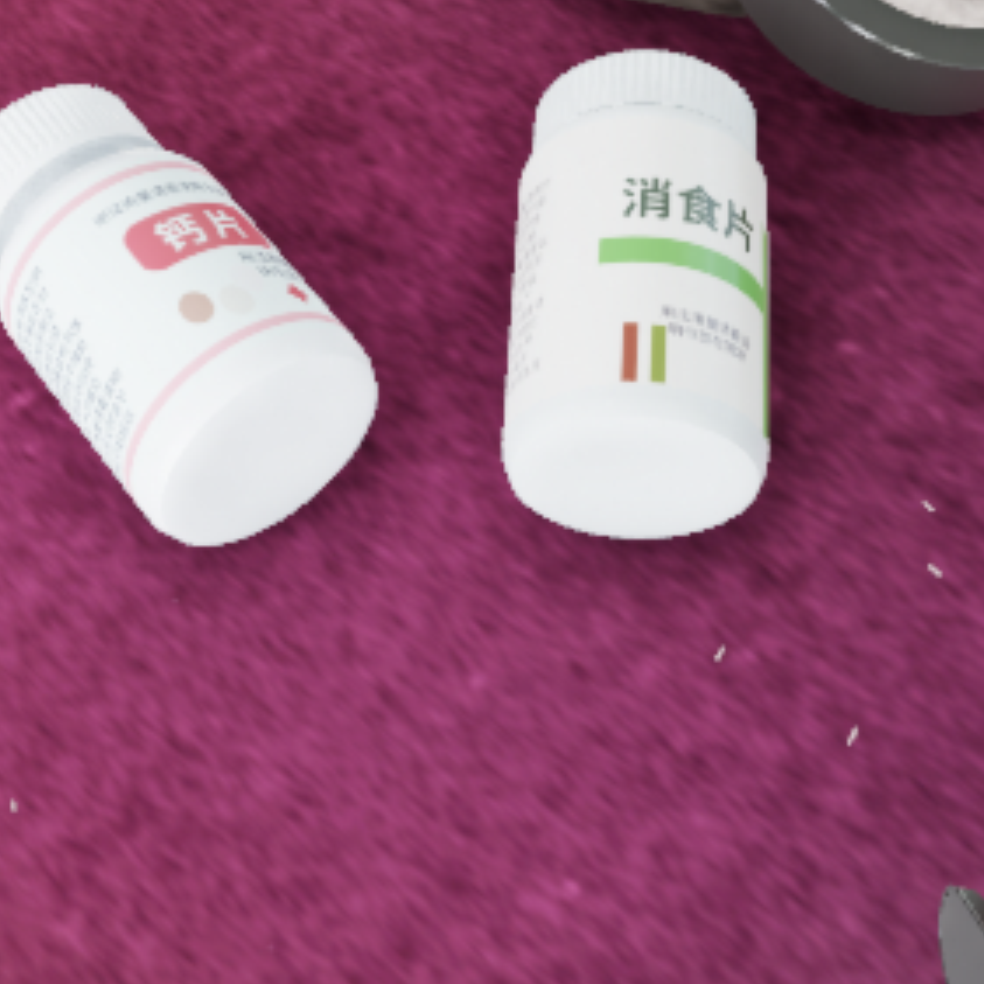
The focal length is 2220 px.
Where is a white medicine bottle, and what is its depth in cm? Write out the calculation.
Pixel: (684, 204)
Edge pixels: (635, 105), (635, 539)
Size in pixels = 539 - 105 = 434 px
Real size ≈ 5.7 cm
Distance from the camera = focal length * real size / size in pixels = 2220 * 5.7 / 434 = 29.2 cm
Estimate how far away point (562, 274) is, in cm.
28.4
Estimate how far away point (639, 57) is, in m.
0.300
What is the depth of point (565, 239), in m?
0.287
